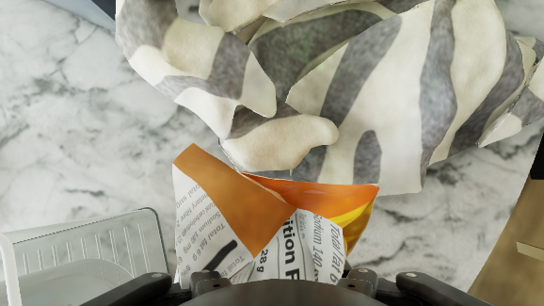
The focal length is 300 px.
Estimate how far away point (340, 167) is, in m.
0.216
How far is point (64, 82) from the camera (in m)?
0.239
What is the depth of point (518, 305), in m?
0.905
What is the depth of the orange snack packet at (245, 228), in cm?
13.9
